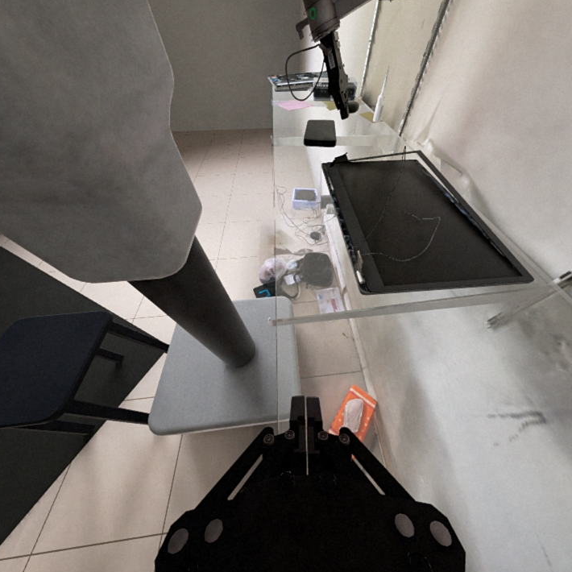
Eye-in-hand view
<question>How far does the camera sit from the black screen @ (415, 243)? Report lengths in centimeters. A rough figure will do.</question>
<answer>29</answer>
<question>distance from fingertips to pixel (131, 140)? Report lengths in centimeters. A rough figure will do.</question>
<answer>26</answer>
<question>Before grasping, in my camera's picture, do I need to go up or down to point straight at the black screen @ (415, 243)?</question>
<answer>up</answer>
<question>Pixel (101, 176) within 38 centimeters of the fingers' ends? (yes/no)</question>
<answer>yes</answer>
<question>How much reach is still needed along the approach axis to get level with pixel (149, 19)? Report lengths in centimeters. A rough figure will do.</question>
<answer>11</answer>
<question>In the wrist view, how should the gripper be shifted to sit in line with pixel (149, 19)? Report lengths in centimeters. A rough figure will do.</question>
<answer>16 left, 33 up</answer>
